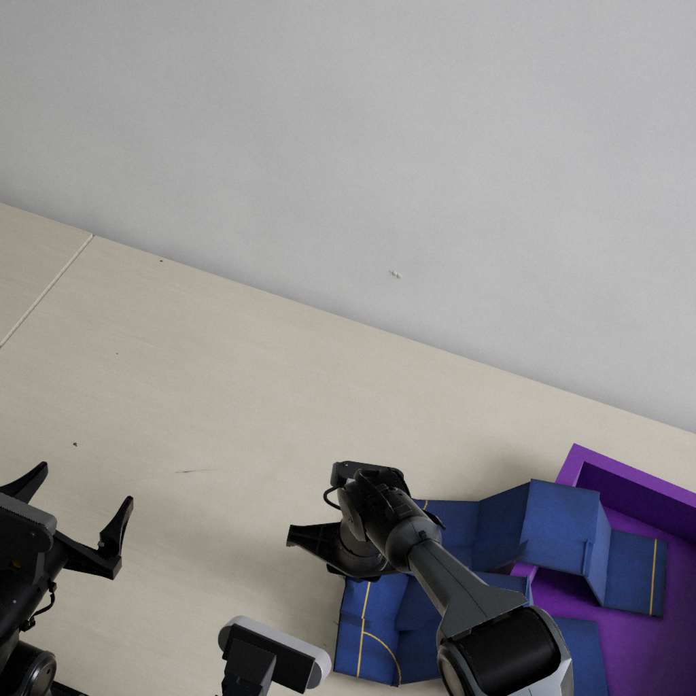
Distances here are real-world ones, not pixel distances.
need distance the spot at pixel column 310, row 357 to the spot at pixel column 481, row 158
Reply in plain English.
The segment joining the spot at pixel column 310, row 357 and the spot at pixel column 481, row 158 has a length of 1.4 feet.

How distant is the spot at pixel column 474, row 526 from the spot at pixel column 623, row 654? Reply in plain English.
The spot at pixel column 623, row 654 and the spot at pixel column 474, row 526 are 0.8 feet apart.

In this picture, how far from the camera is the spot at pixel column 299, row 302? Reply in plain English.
The depth of the spot at pixel column 299, row 302 is 5.8 feet.

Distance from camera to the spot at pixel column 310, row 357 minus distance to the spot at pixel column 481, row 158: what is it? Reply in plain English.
Subtracting the depth of the spot at pixel column 481, row 158 from that of the spot at pixel column 310, row 357 gives 0.9 feet.

